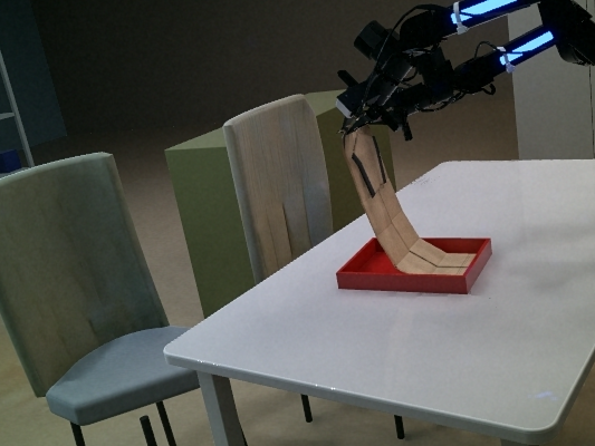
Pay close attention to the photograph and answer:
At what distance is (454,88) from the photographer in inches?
60.64

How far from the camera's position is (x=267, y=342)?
1.35m

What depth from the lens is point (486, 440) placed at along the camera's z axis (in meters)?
2.12

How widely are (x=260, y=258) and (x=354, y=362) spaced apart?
0.99 metres

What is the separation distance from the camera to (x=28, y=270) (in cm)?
196.8

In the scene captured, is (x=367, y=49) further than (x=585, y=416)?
No

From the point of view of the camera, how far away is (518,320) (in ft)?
4.13

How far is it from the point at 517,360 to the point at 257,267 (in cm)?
115.6

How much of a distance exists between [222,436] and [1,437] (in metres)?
1.57

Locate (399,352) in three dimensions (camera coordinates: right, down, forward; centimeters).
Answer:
(17.9, 22.9, 122.6)

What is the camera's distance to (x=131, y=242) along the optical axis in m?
2.14

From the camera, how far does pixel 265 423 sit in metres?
2.42

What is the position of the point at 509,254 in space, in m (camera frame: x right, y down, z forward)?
(0.474, 0.071, 1.554)

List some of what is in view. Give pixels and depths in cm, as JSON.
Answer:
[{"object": "box", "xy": [370, 262], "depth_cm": 164.7}]

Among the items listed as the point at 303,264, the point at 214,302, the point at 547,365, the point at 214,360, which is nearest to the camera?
the point at 547,365

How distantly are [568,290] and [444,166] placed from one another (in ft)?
3.58

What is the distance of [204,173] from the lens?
3.02m

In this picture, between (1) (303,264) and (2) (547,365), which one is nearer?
(2) (547,365)
